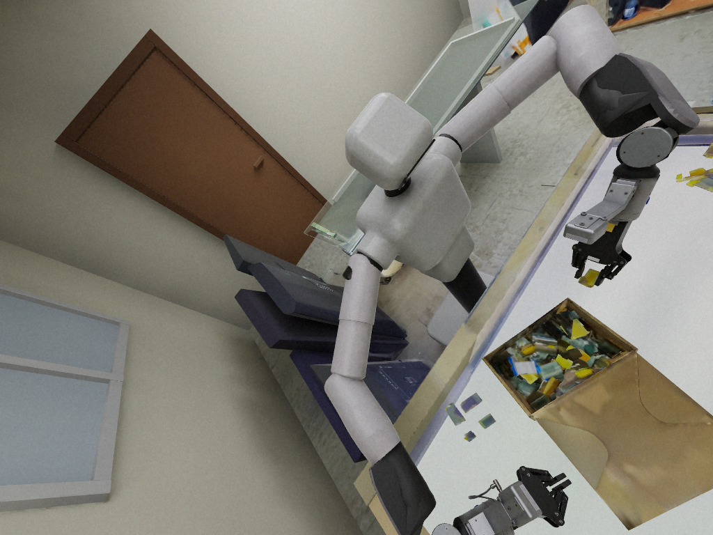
Question: In the actual world, the point at x=208, y=495 is how far from the brown cardboard box at pixel x=636, y=405?
Answer: 153.2 cm

Question: Which is nearer to us in this shot, the point at x=103, y=380 or the brown cardboard box at pixel x=636, y=405?
Answer: The brown cardboard box at pixel x=636, y=405

Question: which one is more distant the point at x=231, y=423 or the point at x=569, y=79
Answer: The point at x=231, y=423

